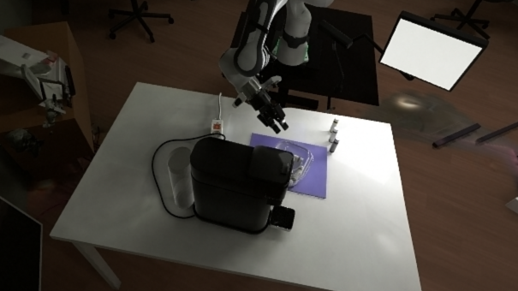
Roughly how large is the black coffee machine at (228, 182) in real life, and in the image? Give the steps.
True span ≈ 27.3 cm
Endpoints: (191, 174), (284, 196)
Span in pixels = √((284 − 191)² + (196 − 174)²) = 96 px
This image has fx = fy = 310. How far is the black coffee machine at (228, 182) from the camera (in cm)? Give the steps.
Distance = focal length × true span / span in pixels = 310 × 27.3 / 96 = 88.2 cm
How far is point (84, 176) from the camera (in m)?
1.153
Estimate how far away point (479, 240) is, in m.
1.949
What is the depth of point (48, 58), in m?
1.694
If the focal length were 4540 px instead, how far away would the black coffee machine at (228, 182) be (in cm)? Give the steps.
Distance = focal length × true span / span in pixels = 4540 × 27.3 / 96 = 1291.1 cm
